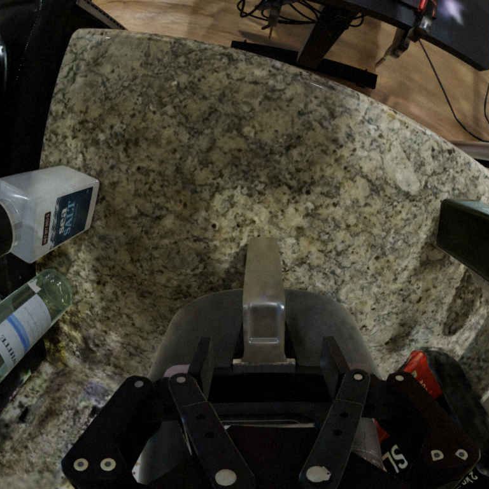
alignment move for the clear bottle located at (11, 337)?
left 30.1 cm / down 6.4 cm
How far is the sea salt jar located at (37, 200) from the end effector fingertips?
23.7 cm
how much do we shift the wrist sideways to center the fingers on the spot at (38, 160)
left 32.8 cm
how far away is the clear bottle located at (11, 337) from the camera in this shot
22.7 cm
Where do I need to move, side to side and up and down, to be pointing at the spot at (106, 105)?
left 19.6 cm / up 20.4 cm
sideways move needed to align with the spot at (184, 200)?
left 9.5 cm
